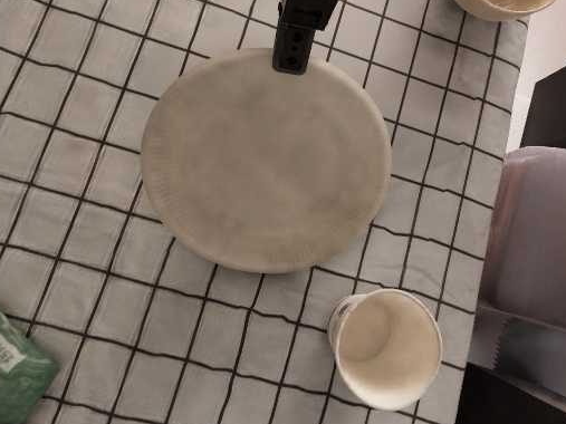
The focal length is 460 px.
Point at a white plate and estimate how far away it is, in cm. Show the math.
Pixel: (300, 200)
Edges: (142, 137), (388, 184)
Span in pixels = √((388 - 142)² + (184 - 137)²) = 250 px
Real span ≈ 17.7 cm
Depth = focal length × real span / span in pixels = 460 × 17.7 / 250 = 32.6 cm
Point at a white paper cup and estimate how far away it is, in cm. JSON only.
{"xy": [368, 327], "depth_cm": 38.1}
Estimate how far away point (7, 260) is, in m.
0.34
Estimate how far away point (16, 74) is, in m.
0.36
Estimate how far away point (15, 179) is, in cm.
35.2
